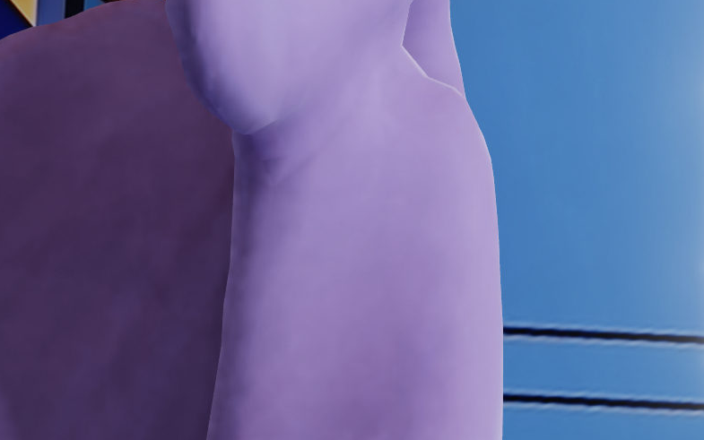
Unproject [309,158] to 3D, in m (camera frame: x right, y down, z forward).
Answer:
(-0.005, -0.007, 0.109)

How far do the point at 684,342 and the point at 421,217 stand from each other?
1.420 ft

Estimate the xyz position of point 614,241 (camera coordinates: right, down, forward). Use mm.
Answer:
(147, 12, 500)

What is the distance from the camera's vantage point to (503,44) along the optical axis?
501 millimetres

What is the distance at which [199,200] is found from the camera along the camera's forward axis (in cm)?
18.6

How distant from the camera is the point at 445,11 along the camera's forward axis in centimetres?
15.1

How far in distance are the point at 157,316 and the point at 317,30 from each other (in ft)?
0.298

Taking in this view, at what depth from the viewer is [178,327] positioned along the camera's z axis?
0.166 meters

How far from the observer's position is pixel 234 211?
0.115 m

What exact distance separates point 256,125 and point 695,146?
0.462 m

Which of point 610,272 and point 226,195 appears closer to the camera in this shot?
point 226,195

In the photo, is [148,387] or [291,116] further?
[148,387]

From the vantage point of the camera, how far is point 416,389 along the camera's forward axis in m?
0.096

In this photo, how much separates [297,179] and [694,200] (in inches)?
17.30

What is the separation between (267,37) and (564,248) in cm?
44.5

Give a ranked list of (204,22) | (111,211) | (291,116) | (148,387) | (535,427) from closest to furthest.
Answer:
(204,22)
(291,116)
(148,387)
(111,211)
(535,427)

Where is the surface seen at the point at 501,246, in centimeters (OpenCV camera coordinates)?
(8.4, 1.5, 50.0)

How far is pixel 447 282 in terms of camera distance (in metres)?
0.106

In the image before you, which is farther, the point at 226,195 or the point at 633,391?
the point at 633,391

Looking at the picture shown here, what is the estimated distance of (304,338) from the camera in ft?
0.340

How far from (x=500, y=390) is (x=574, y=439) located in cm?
41.7

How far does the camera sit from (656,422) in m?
0.498

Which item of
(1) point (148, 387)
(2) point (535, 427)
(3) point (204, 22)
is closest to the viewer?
(3) point (204, 22)
